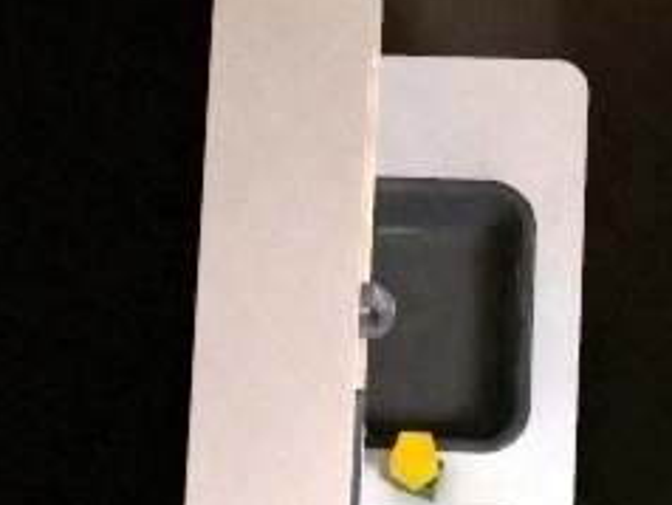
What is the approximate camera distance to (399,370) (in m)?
4.54

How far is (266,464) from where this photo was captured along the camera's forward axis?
4034 millimetres

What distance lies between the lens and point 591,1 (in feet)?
17.05

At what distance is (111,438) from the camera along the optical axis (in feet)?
16.55

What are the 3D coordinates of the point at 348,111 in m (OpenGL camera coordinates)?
(0.010, 0.109, -4.134)

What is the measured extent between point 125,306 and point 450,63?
63.3cm

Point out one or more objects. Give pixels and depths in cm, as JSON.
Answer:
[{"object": "yellow block", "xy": [413, 464], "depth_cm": 437.0}]

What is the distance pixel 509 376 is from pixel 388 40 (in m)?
0.76

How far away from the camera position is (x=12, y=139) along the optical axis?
515.7 centimetres

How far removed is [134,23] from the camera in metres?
5.20

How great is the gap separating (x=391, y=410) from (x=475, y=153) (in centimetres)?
23.1

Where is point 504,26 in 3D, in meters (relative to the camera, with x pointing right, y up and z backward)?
(0.163, 0.220, -5.190)

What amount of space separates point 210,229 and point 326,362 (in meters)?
0.14

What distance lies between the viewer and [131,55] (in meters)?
5.18

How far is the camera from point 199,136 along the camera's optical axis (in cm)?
515.2
